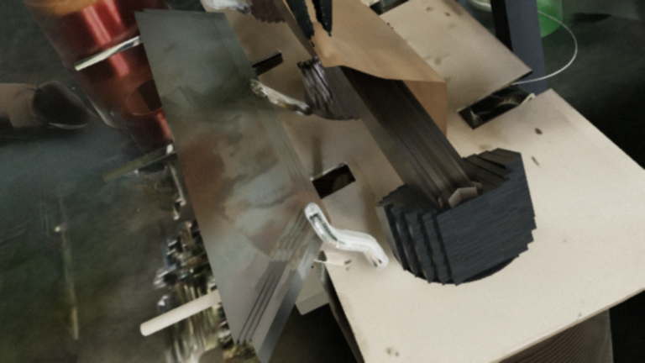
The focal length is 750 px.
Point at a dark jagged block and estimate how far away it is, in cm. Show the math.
Location: (458, 233)
Edge pixels: (393, 254), (529, 192)
Span in pixels = sqrt((529 - 393)^2 + (254 - 192)^2) = 149 px
True span: about 9.2 cm
Depth = focal length * true span / span in pixels = 750 * 9.2 / 149 = 46.3 cm
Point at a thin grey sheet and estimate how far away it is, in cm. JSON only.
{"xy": [207, 88], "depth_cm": 63.2}
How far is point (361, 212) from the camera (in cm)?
53.5
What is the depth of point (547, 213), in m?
0.48
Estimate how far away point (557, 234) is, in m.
0.47
